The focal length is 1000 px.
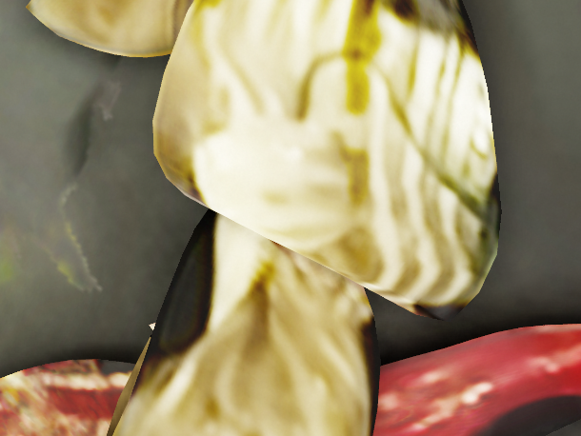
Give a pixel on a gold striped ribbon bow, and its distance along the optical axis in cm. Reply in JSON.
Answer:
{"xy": [310, 163], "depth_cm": 14.2}

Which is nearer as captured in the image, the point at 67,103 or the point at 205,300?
the point at 205,300

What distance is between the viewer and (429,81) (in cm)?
14.1

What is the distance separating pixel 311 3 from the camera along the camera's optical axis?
0.142m

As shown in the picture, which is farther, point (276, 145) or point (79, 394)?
point (79, 394)

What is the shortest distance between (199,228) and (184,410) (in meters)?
0.027

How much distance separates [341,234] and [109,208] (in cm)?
6.5

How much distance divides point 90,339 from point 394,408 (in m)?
0.064

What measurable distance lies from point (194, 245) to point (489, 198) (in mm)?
44

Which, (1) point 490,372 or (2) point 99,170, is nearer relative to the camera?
(1) point 490,372

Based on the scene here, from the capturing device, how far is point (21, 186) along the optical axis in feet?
0.658

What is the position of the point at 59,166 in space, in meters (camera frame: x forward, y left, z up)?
(0.197, 0.045, 0.010)

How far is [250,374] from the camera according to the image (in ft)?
0.480

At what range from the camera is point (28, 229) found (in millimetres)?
201

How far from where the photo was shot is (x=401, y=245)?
144mm

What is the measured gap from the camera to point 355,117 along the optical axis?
140mm

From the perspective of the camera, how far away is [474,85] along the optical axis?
14.1 cm

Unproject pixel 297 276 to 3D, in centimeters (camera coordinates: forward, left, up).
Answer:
(15.3, -0.1, -0.9)
